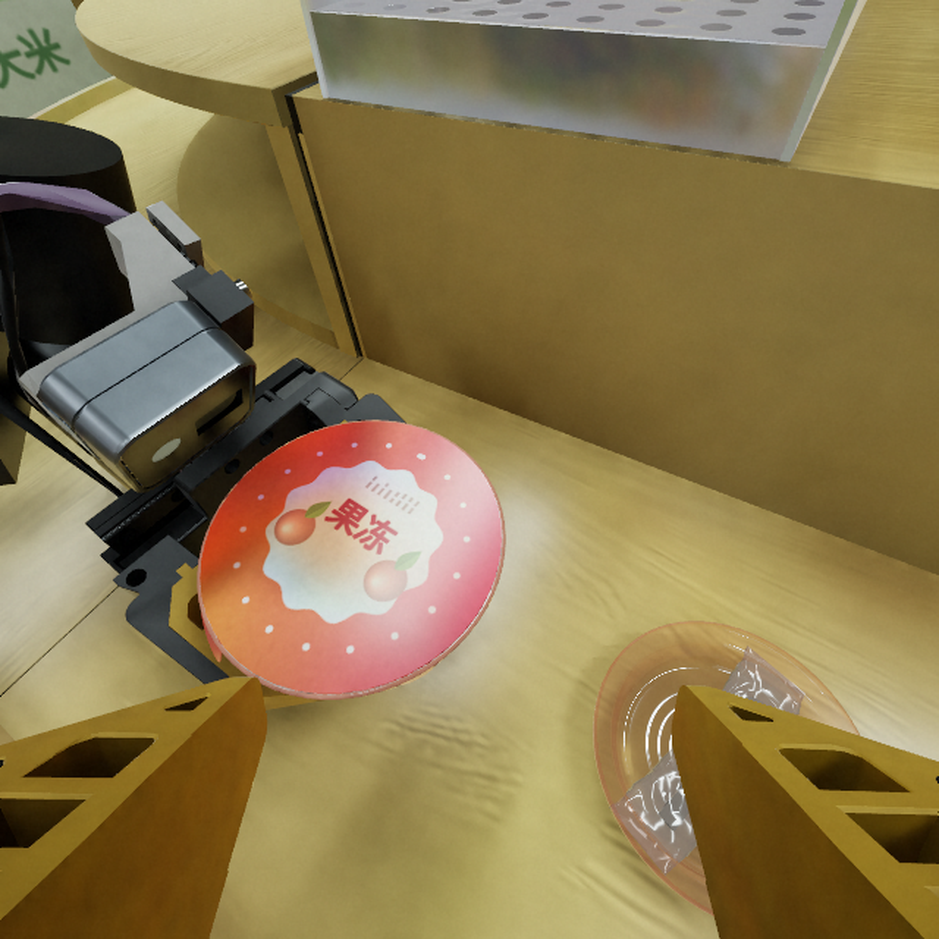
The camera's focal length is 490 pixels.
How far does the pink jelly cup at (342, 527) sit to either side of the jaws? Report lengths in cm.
3.8 to the left
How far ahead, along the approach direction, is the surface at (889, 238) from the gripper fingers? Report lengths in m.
0.089
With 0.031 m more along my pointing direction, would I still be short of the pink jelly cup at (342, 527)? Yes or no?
yes
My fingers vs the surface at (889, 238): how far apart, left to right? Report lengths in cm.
12.0 to the right
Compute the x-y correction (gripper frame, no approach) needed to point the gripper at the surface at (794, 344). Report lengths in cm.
11.5 to the right and 5.0 up
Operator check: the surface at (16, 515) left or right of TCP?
left
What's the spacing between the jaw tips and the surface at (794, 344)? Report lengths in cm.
16.9
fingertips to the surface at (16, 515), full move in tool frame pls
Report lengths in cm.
24.7 to the left, 4.7 down and 16.2 forward
